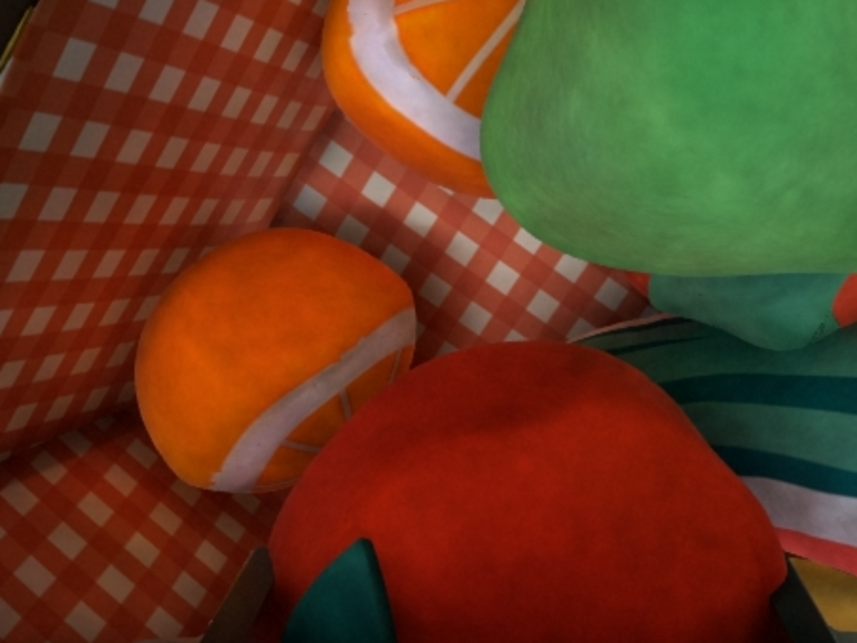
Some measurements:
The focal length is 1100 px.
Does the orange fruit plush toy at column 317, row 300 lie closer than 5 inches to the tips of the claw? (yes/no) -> yes
